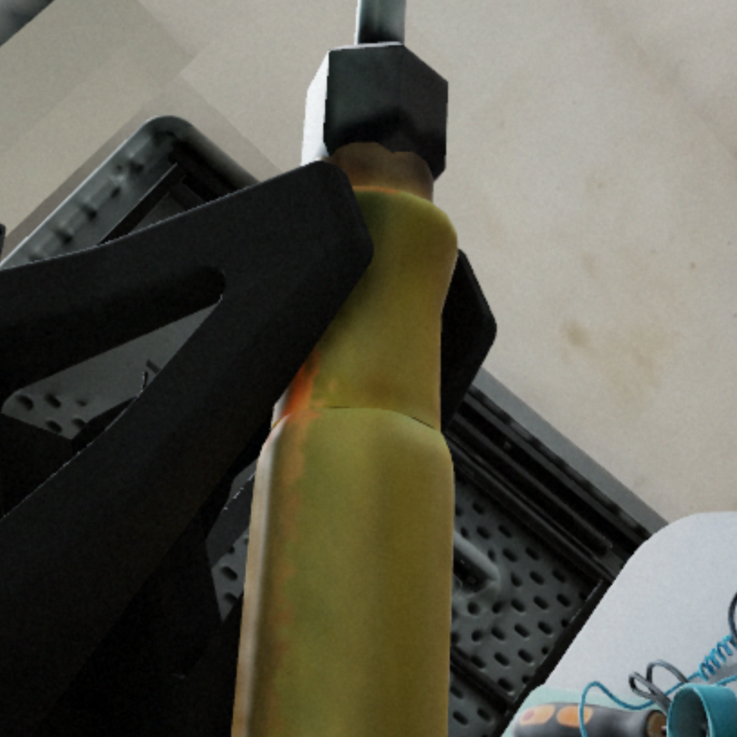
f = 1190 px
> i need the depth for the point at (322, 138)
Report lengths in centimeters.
roughly 13.0 cm
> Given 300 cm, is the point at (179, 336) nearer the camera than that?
yes
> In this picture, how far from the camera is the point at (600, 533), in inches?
roughly 60.1 in
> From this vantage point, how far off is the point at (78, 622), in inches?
roughly 4.7 in
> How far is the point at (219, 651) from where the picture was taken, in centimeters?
roughly 14.2 cm
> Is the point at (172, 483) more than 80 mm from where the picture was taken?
yes
